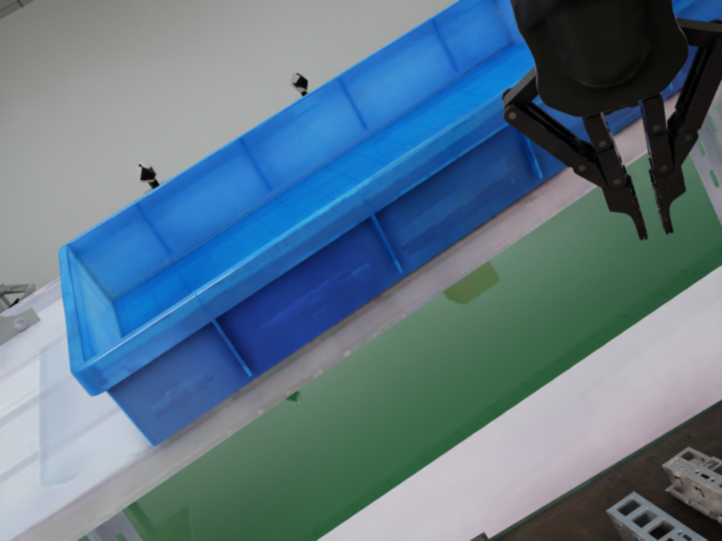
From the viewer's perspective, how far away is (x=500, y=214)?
0.606 m

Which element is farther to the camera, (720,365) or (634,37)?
(720,365)

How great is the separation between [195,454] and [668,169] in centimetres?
35.7

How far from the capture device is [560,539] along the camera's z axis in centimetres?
65.1

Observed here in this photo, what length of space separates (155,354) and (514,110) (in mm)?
262

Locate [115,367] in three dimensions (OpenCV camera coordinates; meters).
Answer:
(-0.151, 0.060, 0.507)

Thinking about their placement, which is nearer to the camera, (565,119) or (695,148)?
(565,119)

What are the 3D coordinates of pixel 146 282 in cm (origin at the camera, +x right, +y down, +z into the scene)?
(-21.9, 1.3, 84.1)

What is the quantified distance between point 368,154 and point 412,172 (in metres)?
0.304

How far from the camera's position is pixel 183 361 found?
533 mm

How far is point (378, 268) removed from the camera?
569mm

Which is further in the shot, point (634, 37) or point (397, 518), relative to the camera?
point (397, 518)

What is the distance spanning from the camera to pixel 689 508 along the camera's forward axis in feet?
1.975

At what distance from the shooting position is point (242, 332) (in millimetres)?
543

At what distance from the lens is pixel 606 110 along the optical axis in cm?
42.7

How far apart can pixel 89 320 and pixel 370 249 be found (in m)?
0.235

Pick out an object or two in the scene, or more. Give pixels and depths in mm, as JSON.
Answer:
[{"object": "blue plastic bin", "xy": [368, 163], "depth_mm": 820}]

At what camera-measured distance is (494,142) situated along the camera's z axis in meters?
0.575
